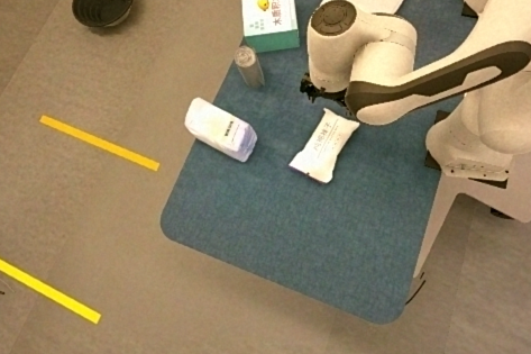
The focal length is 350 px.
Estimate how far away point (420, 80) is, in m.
0.47
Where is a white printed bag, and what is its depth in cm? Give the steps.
Pixel: (322, 159)
Opposite edges: (307, 177), (339, 115)
Size in the image = √((339 − 307)² + (177 − 115)²) = 70 px
True size ≈ 20.0 cm
Distance = focal length × true size ÷ size in the image = 350 × 20.0 ÷ 70 = 100.0 cm
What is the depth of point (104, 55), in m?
2.17
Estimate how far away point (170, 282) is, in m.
1.68
